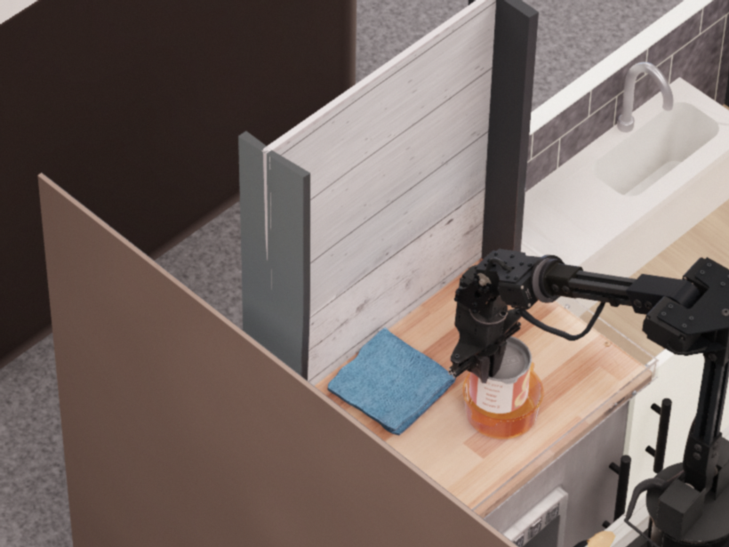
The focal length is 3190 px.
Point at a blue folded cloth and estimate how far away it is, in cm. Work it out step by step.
Location: (399, 368)
Endpoints: (355, 357), (428, 408)
Apparent size = sqrt((428 - 355)^2 + (408 - 357)^2) = 89 px
Real size: about 10.3 cm
Distance = focal length * real size / apparent size = 3190 * 10.3 / 89 = 369.2 cm
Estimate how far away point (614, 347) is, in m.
3.55
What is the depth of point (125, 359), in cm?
346.1
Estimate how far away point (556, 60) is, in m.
4.70
